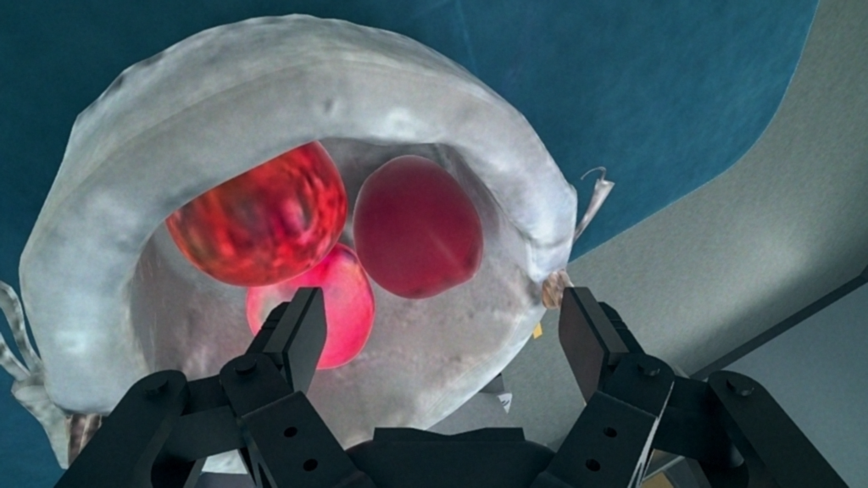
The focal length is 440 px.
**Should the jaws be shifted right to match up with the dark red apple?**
no

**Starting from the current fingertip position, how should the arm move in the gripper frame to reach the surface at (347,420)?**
55 mm to the left, then 124 mm down, then 66 mm forward

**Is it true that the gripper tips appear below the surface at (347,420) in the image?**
no

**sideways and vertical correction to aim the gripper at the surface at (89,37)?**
142 mm to the left, then 86 mm up

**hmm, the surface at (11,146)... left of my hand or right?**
left

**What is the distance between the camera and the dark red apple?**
about 208 mm

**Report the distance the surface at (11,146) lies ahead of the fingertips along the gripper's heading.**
about 58 mm

